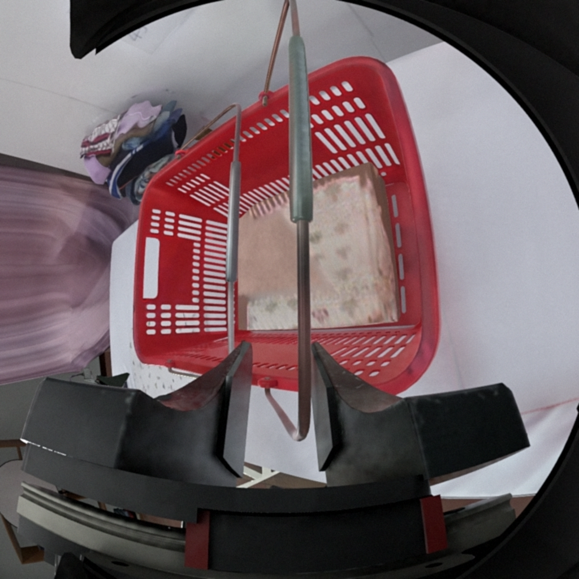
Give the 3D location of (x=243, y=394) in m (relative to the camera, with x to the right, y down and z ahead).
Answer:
(-0.019, 0.045, 0.117)

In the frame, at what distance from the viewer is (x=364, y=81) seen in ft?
0.830

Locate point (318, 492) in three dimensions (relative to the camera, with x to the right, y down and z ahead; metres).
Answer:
(0.003, 0.023, 0.027)

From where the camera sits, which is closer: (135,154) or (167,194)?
(167,194)

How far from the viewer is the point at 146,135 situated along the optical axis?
89.5cm

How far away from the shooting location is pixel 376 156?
384mm

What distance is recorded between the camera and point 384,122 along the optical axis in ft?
1.015

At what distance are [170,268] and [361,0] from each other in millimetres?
568

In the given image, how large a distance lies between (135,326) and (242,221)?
11.24 inches

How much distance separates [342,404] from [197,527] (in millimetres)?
57

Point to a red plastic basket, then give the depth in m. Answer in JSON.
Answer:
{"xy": [380, 98], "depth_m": 0.265}

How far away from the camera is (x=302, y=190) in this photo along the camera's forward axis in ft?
0.395

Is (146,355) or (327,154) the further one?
(146,355)

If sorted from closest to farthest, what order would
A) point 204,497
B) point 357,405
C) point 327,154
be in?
1. point 204,497
2. point 357,405
3. point 327,154

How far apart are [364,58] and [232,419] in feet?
1.049

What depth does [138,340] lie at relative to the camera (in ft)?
1.510

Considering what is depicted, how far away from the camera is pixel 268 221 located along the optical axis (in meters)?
0.493

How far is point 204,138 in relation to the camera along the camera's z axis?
0.375 metres
